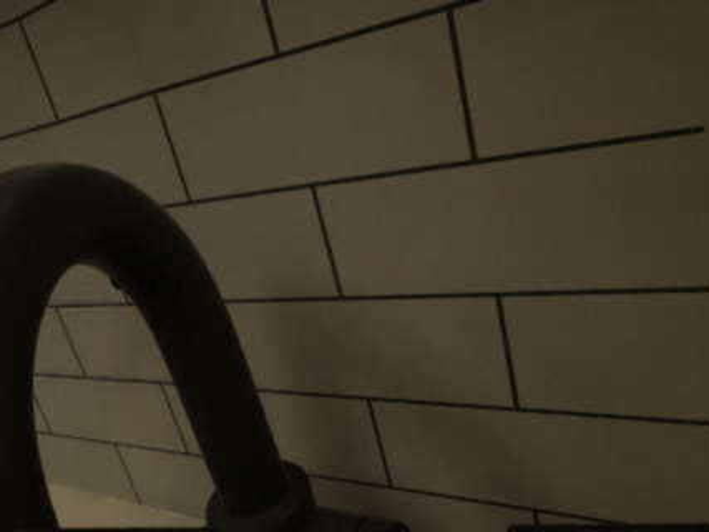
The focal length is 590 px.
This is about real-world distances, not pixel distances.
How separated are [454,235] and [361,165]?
0.106ft

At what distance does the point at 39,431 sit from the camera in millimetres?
313

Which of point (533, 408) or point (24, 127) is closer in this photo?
point (533, 408)

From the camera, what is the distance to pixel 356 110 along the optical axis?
0.161 metres

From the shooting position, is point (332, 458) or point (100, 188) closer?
point (100, 188)

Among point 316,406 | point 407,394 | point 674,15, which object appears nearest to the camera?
point 674,15

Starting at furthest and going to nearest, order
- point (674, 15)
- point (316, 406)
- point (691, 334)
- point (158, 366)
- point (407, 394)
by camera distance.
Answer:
point (158, 366) → point (316, 406) → point (407, 394) → point (691, 334) → point (674, 15)

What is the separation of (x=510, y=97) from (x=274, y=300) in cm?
10.1

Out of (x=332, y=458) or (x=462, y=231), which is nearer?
(x=462, y=231)

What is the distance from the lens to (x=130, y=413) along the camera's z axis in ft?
0.876

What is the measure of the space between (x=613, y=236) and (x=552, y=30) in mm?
50

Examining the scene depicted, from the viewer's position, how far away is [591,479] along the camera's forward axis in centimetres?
17.5

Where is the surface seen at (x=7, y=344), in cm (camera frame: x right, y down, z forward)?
(-5.6, 1.3, 9.4)

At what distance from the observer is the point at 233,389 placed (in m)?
0.179

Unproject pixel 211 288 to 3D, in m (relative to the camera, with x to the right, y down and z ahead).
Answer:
(-0.042, 0.007, 0.173)

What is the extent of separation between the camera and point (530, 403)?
0.569 feet

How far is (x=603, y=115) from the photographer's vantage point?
0.444 ft

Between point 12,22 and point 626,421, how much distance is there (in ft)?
0.769

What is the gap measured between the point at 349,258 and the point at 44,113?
0.425 feet

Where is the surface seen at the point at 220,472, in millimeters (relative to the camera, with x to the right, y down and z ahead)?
(-43, 65, 186)

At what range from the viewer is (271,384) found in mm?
218

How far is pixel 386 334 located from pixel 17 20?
6.55 inches

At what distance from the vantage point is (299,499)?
19.4 cm
